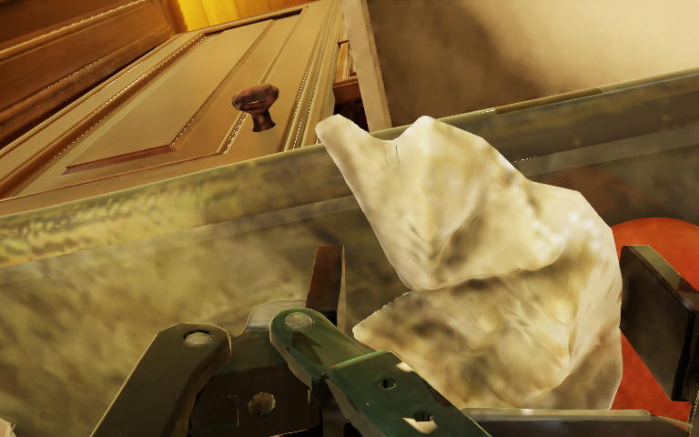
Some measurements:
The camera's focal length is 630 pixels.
the crumpled tissue near (511, 238) distance from the spot at (582, 350) ... 4.7 centimeters
farther item, the spot at (582, 350) vs the crumpled tissue near (511, 238) ... The spot at (582, 350)
camera distance difference the spot at (27, 93) vs the spot at (438, 55) ... 17.2 centimeters
